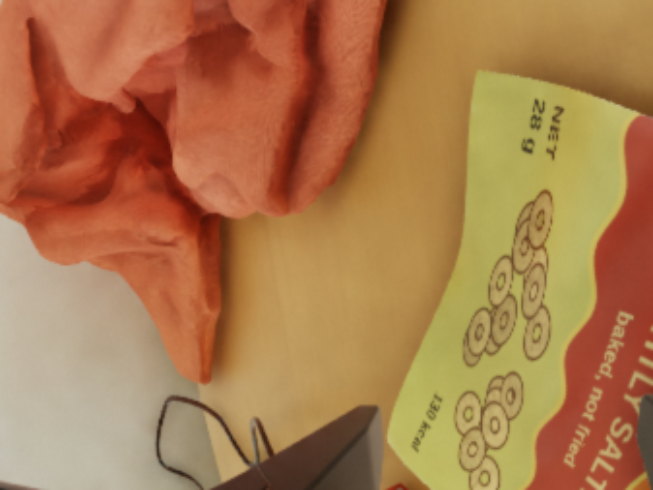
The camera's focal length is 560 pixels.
**Question:** The point at (526, 413) nearer to the lens than the orange cloth located at (185, 31)? Return JSON.
**Answer:** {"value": true}

**Question:** From the camera, how far is the point at (388, 384)? (in cm) Return JSON.
**Answer:** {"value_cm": 21.1}

**Question:** how much farther is the point at (66, 322) compared to the point at (475, 399)
(in cm) Return JSON.
**Answer:** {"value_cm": 31.5}

**Question:** camera to the point at (644, 229) distance pls
(in cm) Return JSON.
**Answer:** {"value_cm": 9.4}

